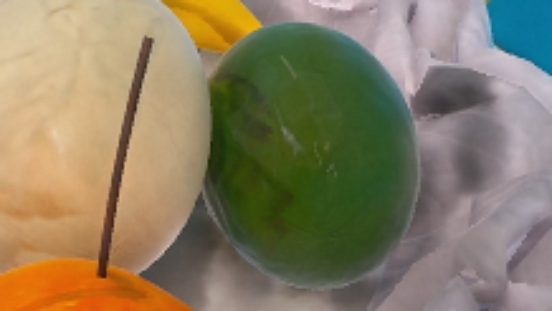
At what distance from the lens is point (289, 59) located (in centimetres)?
15.0

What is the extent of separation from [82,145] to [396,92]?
0.078 m

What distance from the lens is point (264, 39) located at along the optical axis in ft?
0.522

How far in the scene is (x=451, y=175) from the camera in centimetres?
20.5

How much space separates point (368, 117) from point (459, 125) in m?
0.066

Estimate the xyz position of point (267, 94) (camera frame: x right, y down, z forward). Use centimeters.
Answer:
(-0.2, -1.3, 14.6)

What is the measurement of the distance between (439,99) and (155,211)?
0.123 meters

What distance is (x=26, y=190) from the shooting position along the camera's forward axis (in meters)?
0.114

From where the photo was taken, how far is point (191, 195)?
0.132 metres

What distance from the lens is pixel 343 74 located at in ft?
0.493

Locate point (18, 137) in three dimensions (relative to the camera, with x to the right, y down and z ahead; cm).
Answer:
(-4.6, -0.3, 11.5)

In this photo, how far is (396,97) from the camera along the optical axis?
16.0 centimetres

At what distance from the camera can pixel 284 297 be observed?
0.170m
